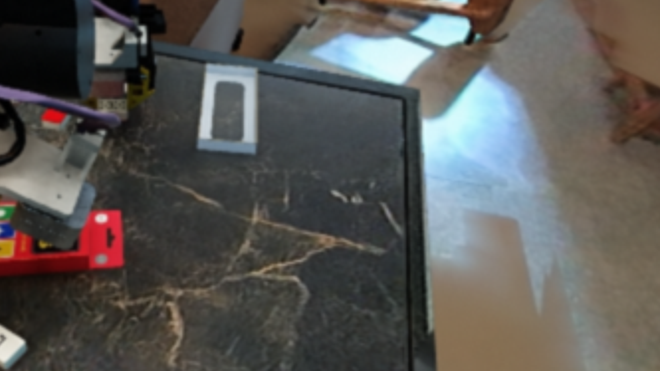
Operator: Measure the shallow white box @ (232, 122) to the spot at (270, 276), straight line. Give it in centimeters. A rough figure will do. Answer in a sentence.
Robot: Taking depth into account, the shallow white box @ (232, 122) and the spot at (270, 276) are 22 centimetres apart.
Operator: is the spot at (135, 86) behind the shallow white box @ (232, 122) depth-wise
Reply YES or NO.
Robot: NO
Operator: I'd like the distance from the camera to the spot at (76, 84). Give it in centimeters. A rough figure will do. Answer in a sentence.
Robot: The spot at (76, 84) lies at roughly 30 centimetres from the camera.
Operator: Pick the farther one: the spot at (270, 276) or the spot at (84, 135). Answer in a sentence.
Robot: Comparing how far the spot at (270, 276) and the spot at (84, 135) are from the camera, the farther is the spot at (270, 276).
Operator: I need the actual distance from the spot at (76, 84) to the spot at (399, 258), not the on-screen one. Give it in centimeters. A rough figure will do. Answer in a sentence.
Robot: In the real scene, the spot at (76, 84) and the spot at (399, 258) are separated by 37 centimetres, point to point.
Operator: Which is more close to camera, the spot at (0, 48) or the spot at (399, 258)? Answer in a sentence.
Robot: Between the spot at (0, 48) and the spot at (399, 258), the one more in the foreground is the spot at (0, 48).
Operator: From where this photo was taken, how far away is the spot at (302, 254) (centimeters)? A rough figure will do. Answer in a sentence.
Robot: The distance from the camera to the spot at (302, 254) is 56 centimetres.
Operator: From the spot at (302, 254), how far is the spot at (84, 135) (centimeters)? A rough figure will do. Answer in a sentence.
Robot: The straight-line distance between the spot at (302, 254) and the spot at (84, 135) is 26 centimetres.
